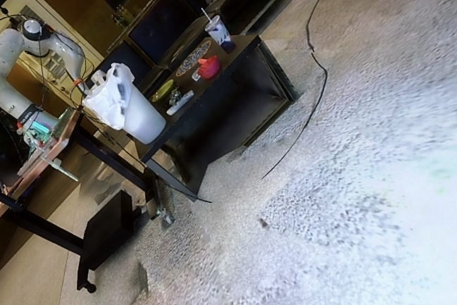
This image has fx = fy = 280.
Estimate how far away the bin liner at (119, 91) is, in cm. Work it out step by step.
True size: about 24.9 cm
Opposite edges: (99, 118), (132, 75)
Size in pixels = sqrt((132 - 99)^2 + (118 - 75)^2) = 54 px
Distance = focal length * true size / size in pixels = 280 * 24.9 / 54 = 129.1 cm
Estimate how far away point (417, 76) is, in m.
1.005
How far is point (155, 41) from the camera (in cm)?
263.2
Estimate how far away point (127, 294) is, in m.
1.432
